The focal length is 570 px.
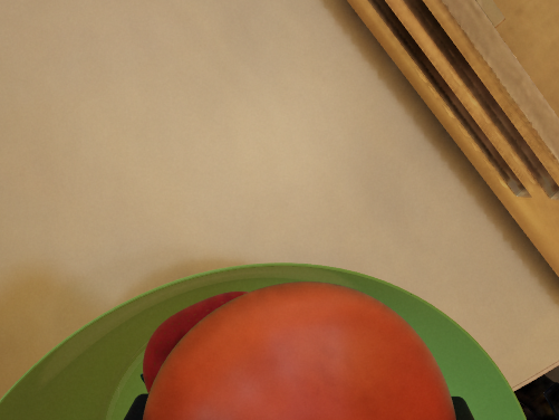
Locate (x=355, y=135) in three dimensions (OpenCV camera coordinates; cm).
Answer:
(3.0, -2.9, 22.0)

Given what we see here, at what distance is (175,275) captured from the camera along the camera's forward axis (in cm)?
21.2

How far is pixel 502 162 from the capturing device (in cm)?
21.5

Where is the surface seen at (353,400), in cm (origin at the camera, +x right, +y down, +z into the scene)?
(1.4, 3.6, 10.6)

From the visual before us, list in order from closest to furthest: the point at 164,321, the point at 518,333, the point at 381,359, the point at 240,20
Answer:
the point at 381,359
the point at 164,321
the point at 240,20
the point at 518,333

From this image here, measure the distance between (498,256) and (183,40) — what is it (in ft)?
0.500

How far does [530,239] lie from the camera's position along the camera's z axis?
0.770ft

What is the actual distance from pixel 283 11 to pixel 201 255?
0.313 feet

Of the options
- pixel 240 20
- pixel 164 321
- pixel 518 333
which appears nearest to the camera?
pixel 164 321

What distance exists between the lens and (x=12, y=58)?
19.7 cm

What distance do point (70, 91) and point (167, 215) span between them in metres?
0.054

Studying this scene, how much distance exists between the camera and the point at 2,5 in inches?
7.69

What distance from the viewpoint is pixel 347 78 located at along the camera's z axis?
218 millimetres

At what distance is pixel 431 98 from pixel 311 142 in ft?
0.160

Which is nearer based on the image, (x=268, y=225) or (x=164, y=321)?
(x=164, y=321)

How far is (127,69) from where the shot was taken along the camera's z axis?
8.02 inches

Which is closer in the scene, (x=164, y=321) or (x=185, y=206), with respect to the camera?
(x=164, y=321)

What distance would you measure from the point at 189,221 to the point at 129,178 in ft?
0.085

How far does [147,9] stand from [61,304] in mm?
109

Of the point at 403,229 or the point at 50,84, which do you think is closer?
the point at 50,84

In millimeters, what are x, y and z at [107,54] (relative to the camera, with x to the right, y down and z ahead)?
(-60, -54, 202)

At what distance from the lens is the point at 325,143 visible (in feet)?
0.716

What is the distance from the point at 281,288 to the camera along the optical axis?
0.129 meters
